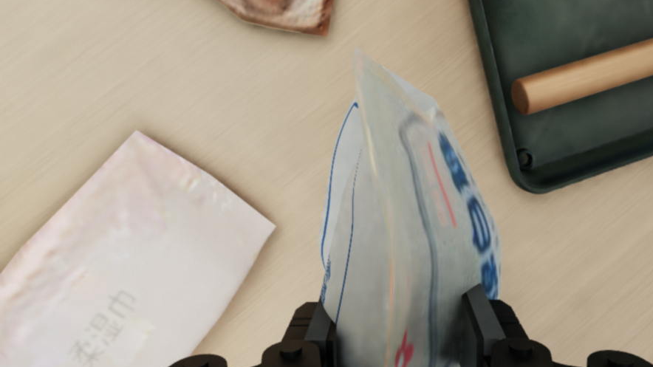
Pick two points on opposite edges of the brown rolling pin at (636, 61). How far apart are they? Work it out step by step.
Physical size ~ 2.3 cm
Opposite edges: (631, 44), (641, 78)
Size in the image = sqrt((641 - 631)**2 + (78 - 44)**2) = 35 px
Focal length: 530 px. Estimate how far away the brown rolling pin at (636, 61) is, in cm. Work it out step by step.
Depth = focal length * physical size / size in the image = 530 * 2.3 / 35 = 34.8 cm
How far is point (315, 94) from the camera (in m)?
0.318
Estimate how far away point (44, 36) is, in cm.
28.3
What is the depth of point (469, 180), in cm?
16.2
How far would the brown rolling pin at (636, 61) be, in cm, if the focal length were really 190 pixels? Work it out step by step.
Depth = focal length * physical size / size in the image = 190 * 2.3 / 35 = 12.5 cm
